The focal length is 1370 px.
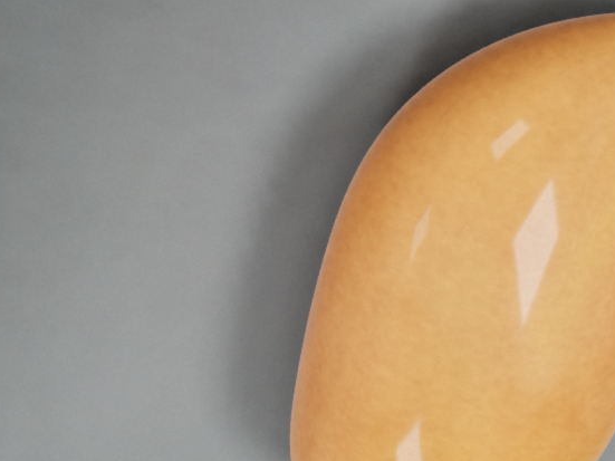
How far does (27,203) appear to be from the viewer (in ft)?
0.904

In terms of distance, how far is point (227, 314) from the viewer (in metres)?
0.293

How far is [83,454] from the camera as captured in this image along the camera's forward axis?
306mm

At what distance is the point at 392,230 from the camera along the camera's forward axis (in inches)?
9.41

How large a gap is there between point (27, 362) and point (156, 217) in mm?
44

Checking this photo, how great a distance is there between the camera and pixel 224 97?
269 mm

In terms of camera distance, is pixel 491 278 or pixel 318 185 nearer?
pixel 491 278

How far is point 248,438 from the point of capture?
308mm

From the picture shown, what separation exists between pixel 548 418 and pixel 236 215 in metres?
0.078

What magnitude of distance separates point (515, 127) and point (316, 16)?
52 millimetres

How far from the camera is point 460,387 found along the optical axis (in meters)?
0.240

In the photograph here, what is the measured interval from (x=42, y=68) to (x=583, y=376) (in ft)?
0.383

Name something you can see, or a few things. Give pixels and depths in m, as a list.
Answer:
- orange mango (406, 396): 0.243 m

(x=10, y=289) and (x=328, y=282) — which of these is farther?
(x=10, y=289)

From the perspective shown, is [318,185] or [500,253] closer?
[500,253]

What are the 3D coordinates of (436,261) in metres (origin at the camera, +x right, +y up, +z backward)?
(0.022, -0.005, -0.236)

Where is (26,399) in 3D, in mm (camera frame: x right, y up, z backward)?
(-61, -36, -297)

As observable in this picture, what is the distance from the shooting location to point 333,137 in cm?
27.6
